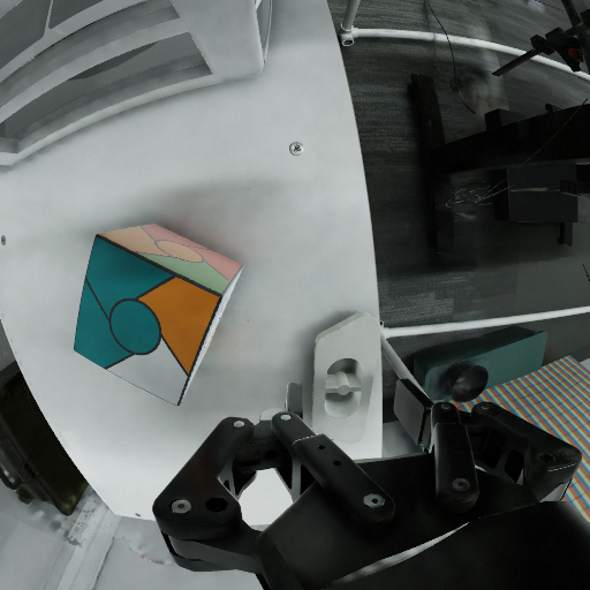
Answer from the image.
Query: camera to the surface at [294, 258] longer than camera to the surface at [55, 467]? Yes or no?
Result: No
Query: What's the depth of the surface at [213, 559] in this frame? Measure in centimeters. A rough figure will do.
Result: 5 centimetres
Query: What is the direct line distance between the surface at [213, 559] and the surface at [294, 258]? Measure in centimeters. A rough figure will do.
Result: 14 centimetres
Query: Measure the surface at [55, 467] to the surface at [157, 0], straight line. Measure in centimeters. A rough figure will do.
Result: 111 centimetres
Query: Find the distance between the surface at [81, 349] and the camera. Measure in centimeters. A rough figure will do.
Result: 11 centimetres
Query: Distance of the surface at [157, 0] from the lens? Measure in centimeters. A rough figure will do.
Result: 6 centimetres
